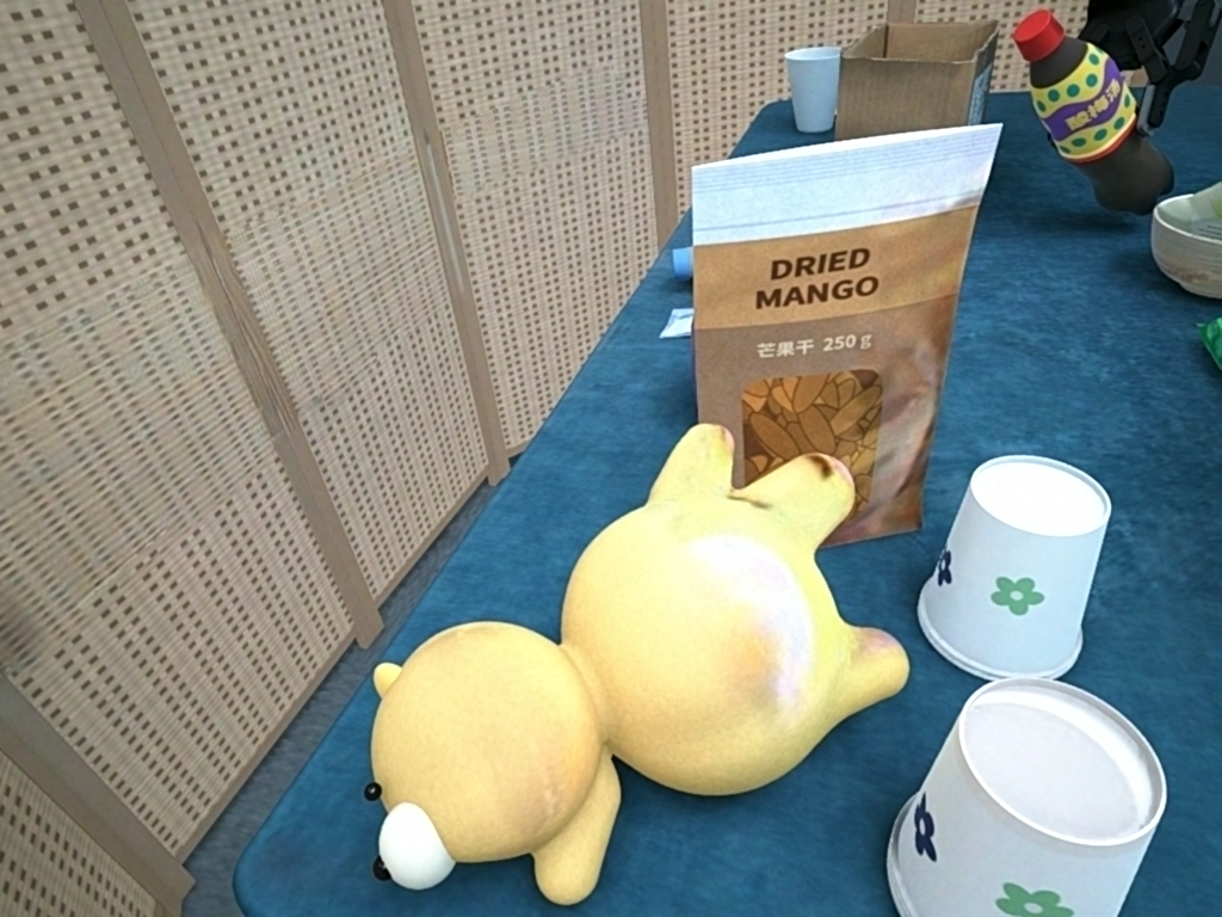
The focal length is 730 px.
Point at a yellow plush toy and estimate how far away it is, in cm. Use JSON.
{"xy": [690, 650], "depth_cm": 26.6}
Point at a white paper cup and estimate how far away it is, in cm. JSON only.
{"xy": [994, 602], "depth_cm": 33.3}
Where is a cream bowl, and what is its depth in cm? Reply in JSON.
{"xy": [1201, 277], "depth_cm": 59.6}
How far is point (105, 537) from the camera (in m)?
0.871
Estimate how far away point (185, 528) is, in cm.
97.3
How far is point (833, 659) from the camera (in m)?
0.288
